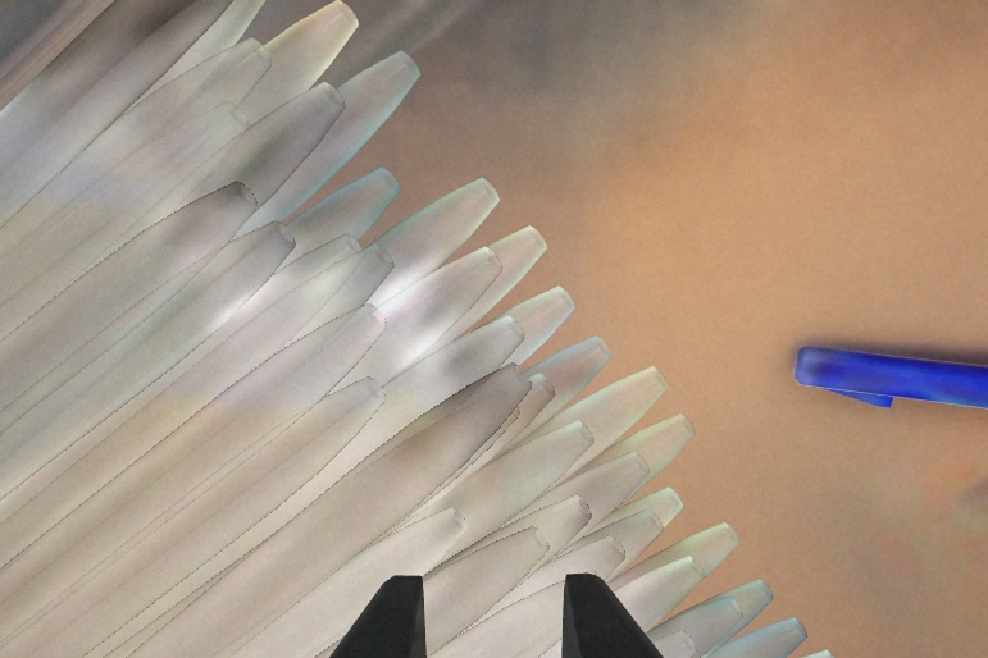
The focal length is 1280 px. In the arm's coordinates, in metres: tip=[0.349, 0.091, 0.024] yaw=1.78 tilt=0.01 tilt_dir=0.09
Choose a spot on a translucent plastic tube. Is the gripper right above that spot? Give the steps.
Translucent plastic tube: at (95, 383)
Spot straight below the gripper: (491, 403)
Error right in the picture ≈ -0.046 m
Error up in the picture ≈ 0.001 m
Picture right, in the arm's axes = (cos(yaw), sin(yaw)) = (cos(1.78), sin(1.78)) = (-0.208, 0.978)
Picture up, in the arm's axes = (-sin(yaw), cos(yaw)) = (-0.978, -0.208)
Move = error right * picture right + error up * picture up = -0.046 * (-0.208, 0.978) + 0.001 * (-0.978, -0.208) = (0.009, -0.045) m
Goal = tip + move = (0.349, 0.091) + (0.009, -0.045) = (0.358, 0.046) m
Length of the move = sqrt(0.009^2 + (-0.045)^2) = 0.046 m
Lined up (within 0.02 m)? 0.046 >= 0.02, so no
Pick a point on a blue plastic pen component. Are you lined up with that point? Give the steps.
Blue plastic pen component: at (882, 385)
Spot straight below the gripper: (491, 403)
Error right in the picture ≈ 0.055 m
Error up in the picture ≈ -0.015 m
Picture right, in the arm's axes = (cos(yaw), sin(yaw)) = (cos(1.78), sin(1.78)) = (-0.208, 0.978)
Picture up, in the arm's axes = (-sin(yaw), cos(yaw)) = (-0.978, -0.208)
Move = error right * picture right + error up * picture up = 0.055 * (-0.208, 0.978) + (-0.015) * (-0.978, -0.208) = (0.003, 0.057) m
Goal = tip + move = (0.349, 0.091) + (0.003, 0.057) = (0.352, 0.148) m
Length of the move = sqrt(0.003^2 + 0.057^2) = 0.057 m
Lined up (within 0.02 m)? 0.057 >= 0.02, so no
